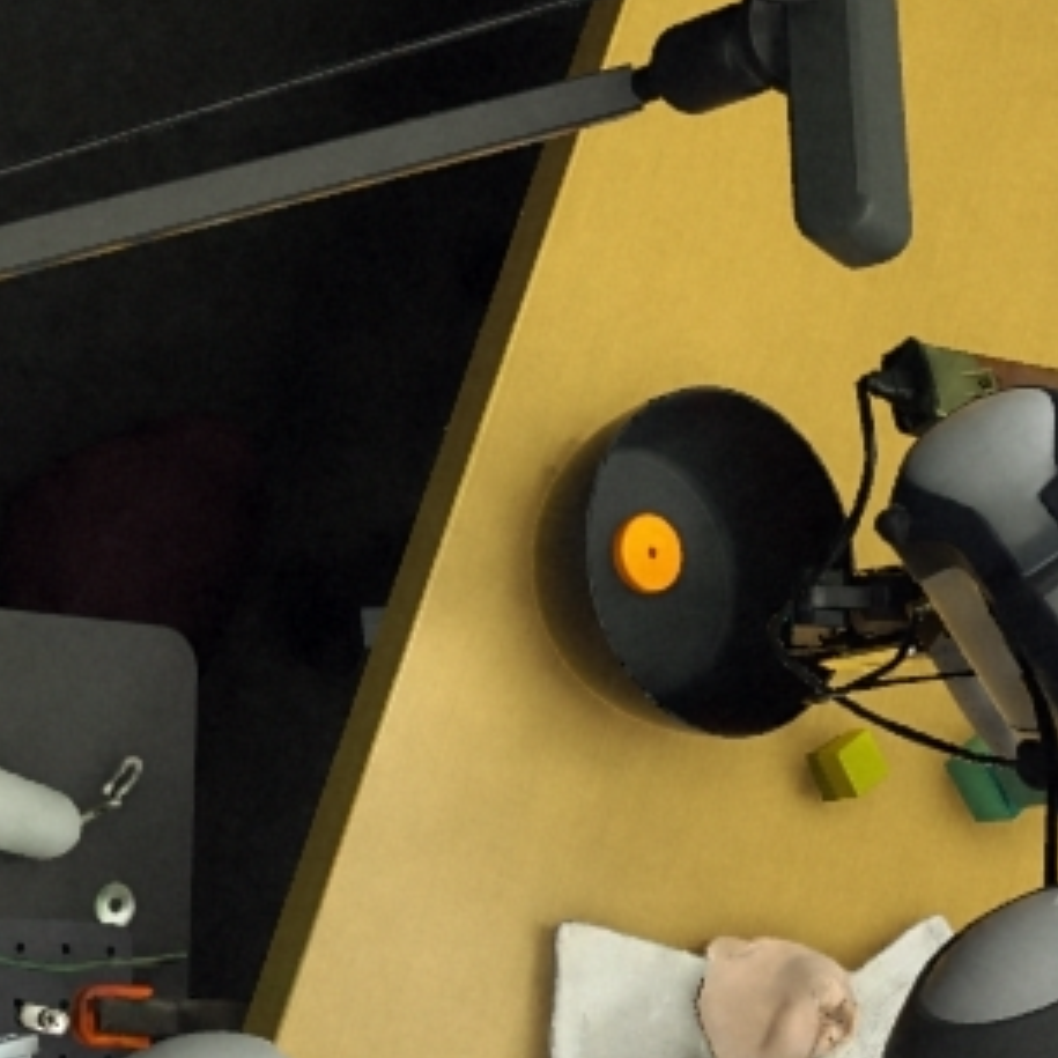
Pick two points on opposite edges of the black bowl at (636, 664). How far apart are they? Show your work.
Physical size ≈ 17.3 cm
Opposite edges: (656, 727), (712, 385)
Size in pixels = √((712 − 656)² + (727 − 385)²) = 347 px
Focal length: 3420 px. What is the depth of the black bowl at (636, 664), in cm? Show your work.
Depth = focal length × physical size ÷ size in pixels = 3420 × 17.3 ÷ 347 = 170.5 cm
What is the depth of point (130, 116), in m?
2.81
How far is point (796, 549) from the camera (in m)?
1.71
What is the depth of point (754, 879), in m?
1.71
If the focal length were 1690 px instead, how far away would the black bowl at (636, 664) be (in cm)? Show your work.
Depth = focal length × physical size ÷ size in pixels = 1690 × 17.3 ÷ 347 = 84.3 cm
